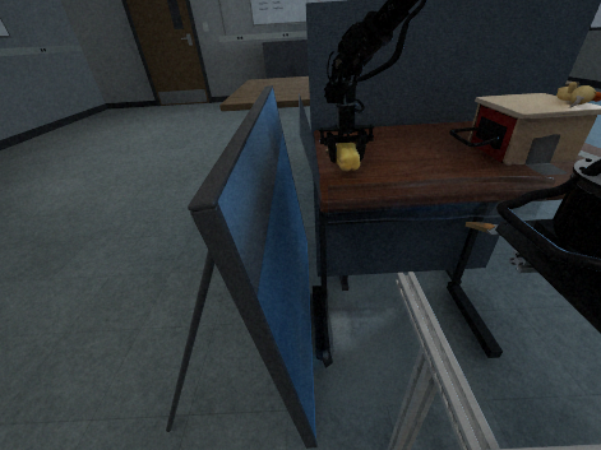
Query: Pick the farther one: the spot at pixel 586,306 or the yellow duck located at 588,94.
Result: the yellow duck located at 588,94
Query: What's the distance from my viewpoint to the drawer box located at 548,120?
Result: approximately 45.2 cm
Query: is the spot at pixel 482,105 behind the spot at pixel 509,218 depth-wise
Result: yes
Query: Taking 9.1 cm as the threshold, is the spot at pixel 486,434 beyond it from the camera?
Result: yes
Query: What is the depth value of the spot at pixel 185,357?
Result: approximately 59.7 cm
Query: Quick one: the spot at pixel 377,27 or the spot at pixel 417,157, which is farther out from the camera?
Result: the spot at pixel 417,157
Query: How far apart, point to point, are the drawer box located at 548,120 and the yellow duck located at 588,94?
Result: approximately 7.4 cm
